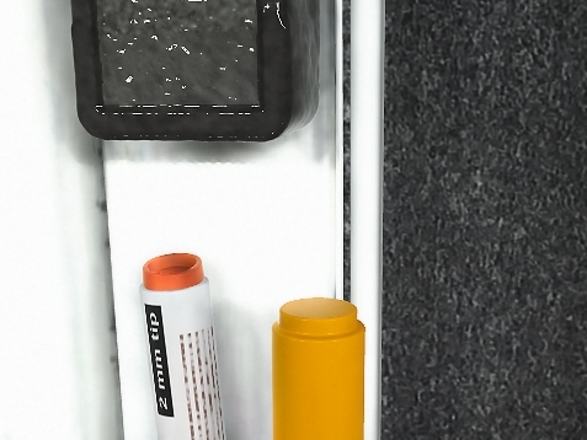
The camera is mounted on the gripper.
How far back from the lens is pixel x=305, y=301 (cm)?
17.8 cm
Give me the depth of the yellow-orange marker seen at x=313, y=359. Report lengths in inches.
6.5 in
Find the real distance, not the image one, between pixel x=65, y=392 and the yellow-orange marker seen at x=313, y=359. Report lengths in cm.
8.5 cm
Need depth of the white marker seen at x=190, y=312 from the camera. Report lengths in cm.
20.8 cm
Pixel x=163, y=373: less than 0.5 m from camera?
Yes
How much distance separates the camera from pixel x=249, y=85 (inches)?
7.0 in
